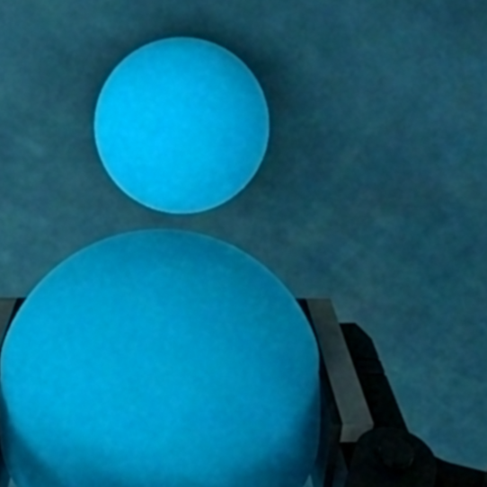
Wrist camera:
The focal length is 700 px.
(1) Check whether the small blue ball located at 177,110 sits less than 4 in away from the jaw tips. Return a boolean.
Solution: True
